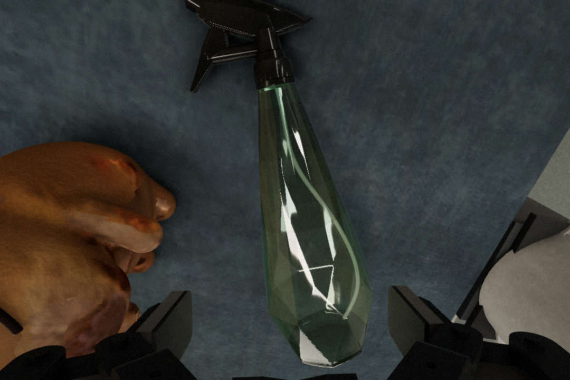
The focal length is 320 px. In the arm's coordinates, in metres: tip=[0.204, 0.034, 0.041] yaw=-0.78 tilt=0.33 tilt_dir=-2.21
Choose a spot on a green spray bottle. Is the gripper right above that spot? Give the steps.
Green spray bottle: pixel (294, 234)
Where the gripper would land: (281, 202)
Offset right in the picture ≈ 0.009 m
Offset up in the picture ≈ -0.022 m
Picture right, in the arm's axes = (cos(yaw), sin(yaw)) = (cos(-0.78), sin(-0.78)) = (0.711, -0.703)
Picture up, in the arm's axes = (-sin(yaw), cos(yaw)) = (0.703, 0.711)
Move = offset right × picture right + offset up × picture up = 0.009 × (0.711, -0.703) + (-0.022) × (0.703, 0.711) = (-0.009, -0.022) m
Target = tip + move = (0.204, 0.034) + (-0.009, -0.022) = (0.195, 0.012) m
Length of the move = √((-0.009)² + (-0.022)²) = 0.024 m
Lined up (within 0.02 m)? 0.024 ≥ 0.02, so no
